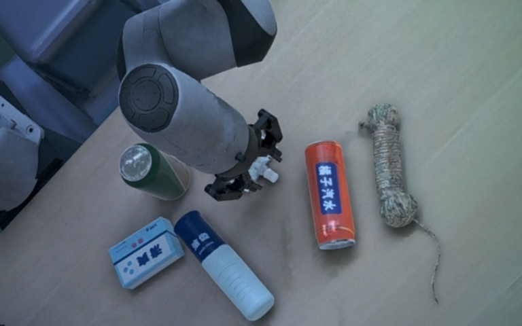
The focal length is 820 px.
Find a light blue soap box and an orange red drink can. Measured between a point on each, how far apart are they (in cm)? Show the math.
Light blue soap box: pixel (132, 255), depth: about 121.9 cm
Orange red drink can: pixel (336, 236), depth: about 109.0 cm
Difference across the image: about 29.3 cm
Depth difference = 121.9 - 109.0 = 12.9 cm
Distance = sqrt(difference across the image^2 + depth difference^2) = sqrt(29.3^2 + 12.9^2) = 32.0 cm
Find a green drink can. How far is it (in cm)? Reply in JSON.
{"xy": [163, 180], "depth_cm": 117.3}
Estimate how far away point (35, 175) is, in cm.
132.9
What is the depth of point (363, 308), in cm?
110.5
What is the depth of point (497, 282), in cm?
105.0
